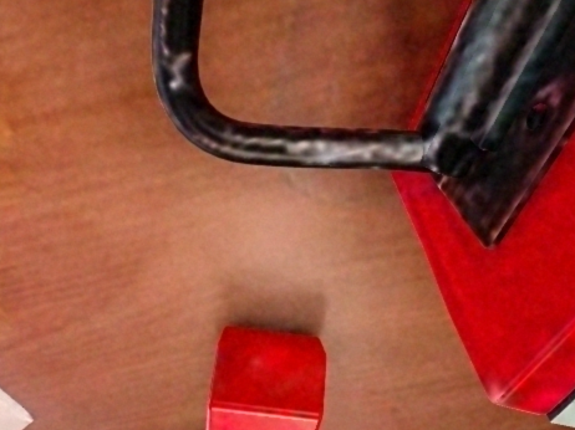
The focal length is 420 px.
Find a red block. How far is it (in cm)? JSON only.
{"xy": [249, 395], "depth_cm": 14.0}
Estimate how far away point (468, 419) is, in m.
0.201
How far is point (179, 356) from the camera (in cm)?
17.8
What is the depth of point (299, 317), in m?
0.164
